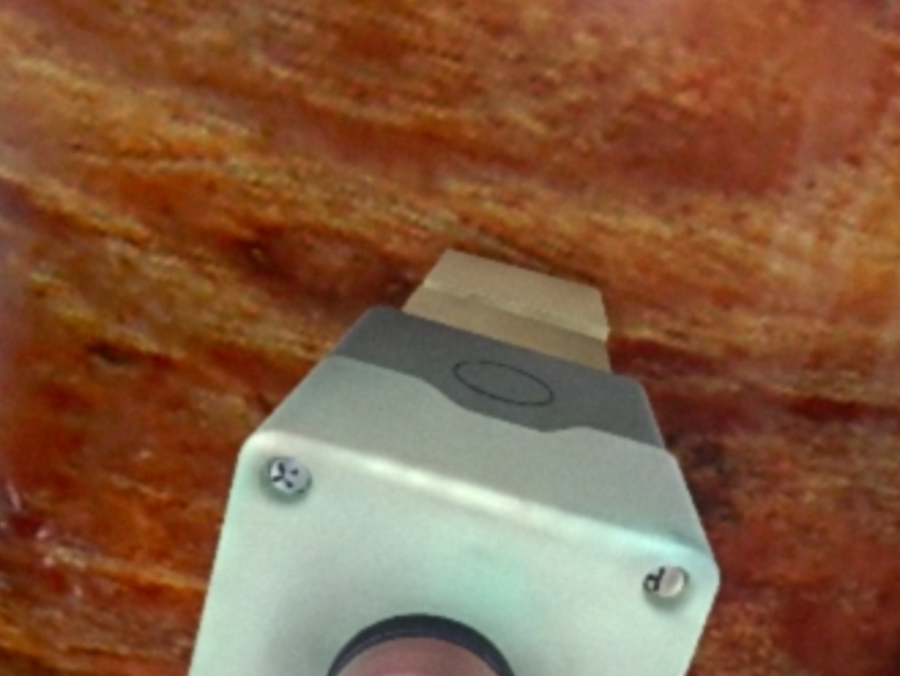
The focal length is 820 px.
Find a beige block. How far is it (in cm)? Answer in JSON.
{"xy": [458, 269], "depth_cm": 27.9}
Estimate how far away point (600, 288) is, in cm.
31.4
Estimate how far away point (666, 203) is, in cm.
30.7
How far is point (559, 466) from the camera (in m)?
0.133
